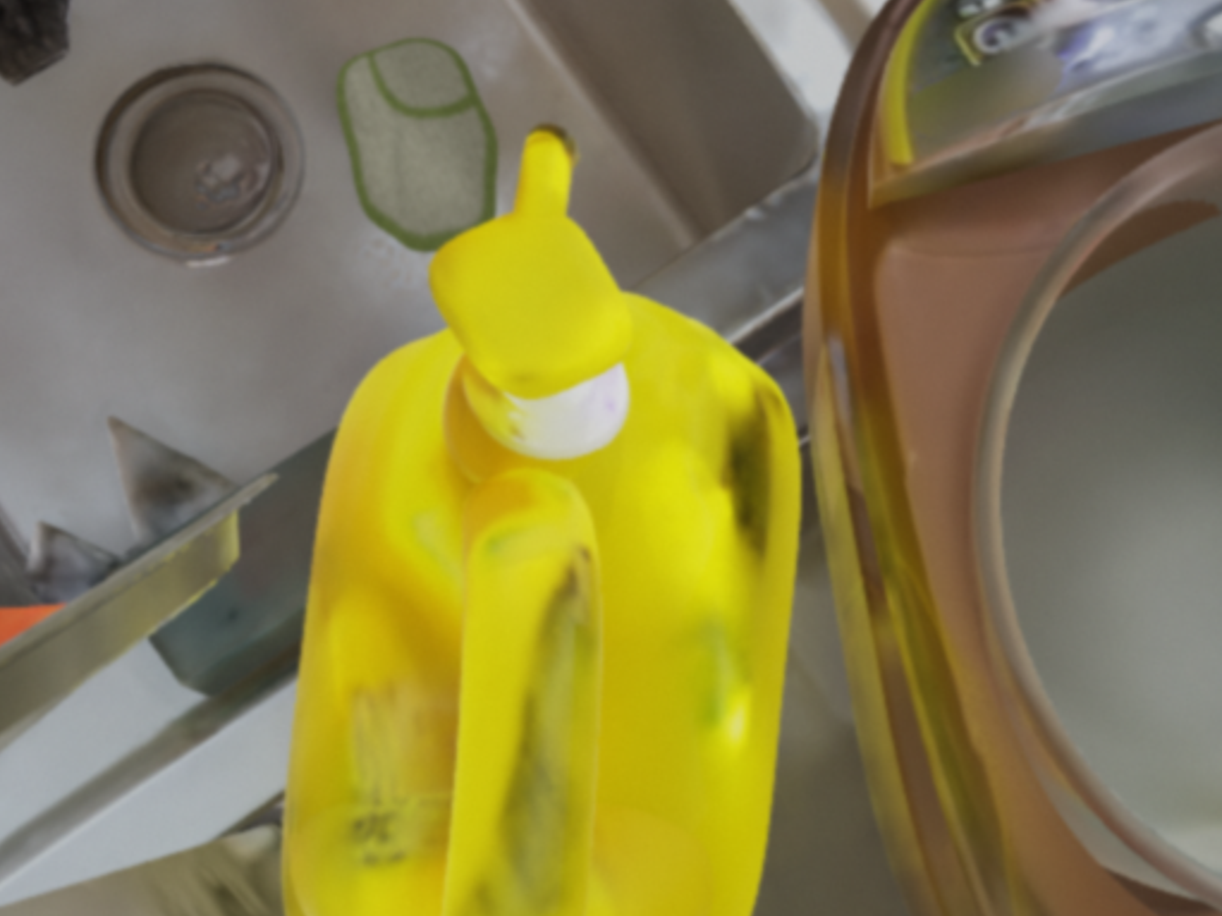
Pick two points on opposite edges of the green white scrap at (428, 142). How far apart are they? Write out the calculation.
Real size ≈ 8.1 cm
Endpoints: (351, 162), (493, 126)
Size in pixels = sqrt((493 - 351)^2 + (162 - 126)^2) = 146 px
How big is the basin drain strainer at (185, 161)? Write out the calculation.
Real size ≈ 8.7 cm
Endpoints: (119, 161), (276, 161)
Size in pixels = 276 - 119 = 157 px
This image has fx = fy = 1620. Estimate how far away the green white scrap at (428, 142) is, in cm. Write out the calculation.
Distance from the camera = focal length * real size / size in pixels = 1620 * 8.1 / 146 = 89.9 cm
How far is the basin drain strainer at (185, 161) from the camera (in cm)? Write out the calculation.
Distance from the camera = focal length * real size / size in pixels = 1620 * 8.7 / 157 = 89.8 cm
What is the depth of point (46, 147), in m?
0.893
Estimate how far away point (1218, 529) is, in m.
0.584
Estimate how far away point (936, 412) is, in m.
0.440
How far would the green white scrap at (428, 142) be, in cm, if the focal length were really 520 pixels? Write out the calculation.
Distance from the camera = focal length * real size / size in pixels = 520 * 8.1 / 146 = 28.8 cm
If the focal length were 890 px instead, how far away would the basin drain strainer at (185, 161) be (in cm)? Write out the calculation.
Distance from the camera = focal length * real size / size in pixels = 890 * 8.7 / 157 = 49.3 cm
